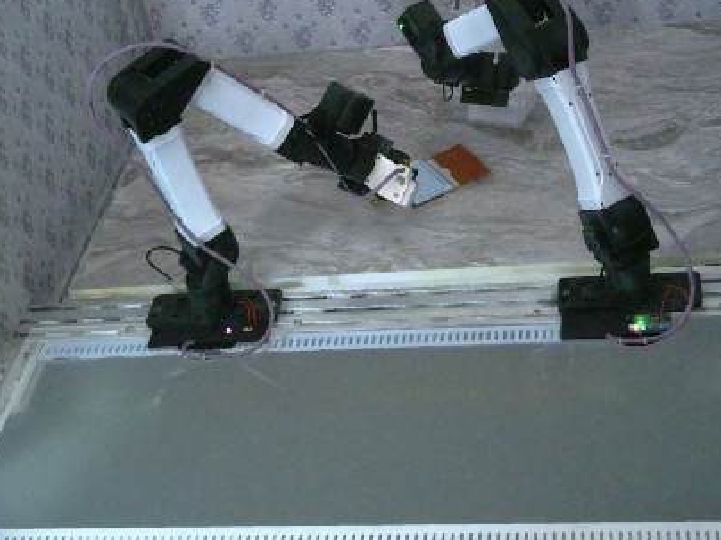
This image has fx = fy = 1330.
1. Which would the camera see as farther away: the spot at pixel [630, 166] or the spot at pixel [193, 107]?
spot at pixel [193, 107]
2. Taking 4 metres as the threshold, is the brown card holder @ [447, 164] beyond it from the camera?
Nope.
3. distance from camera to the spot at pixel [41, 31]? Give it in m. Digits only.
2.18
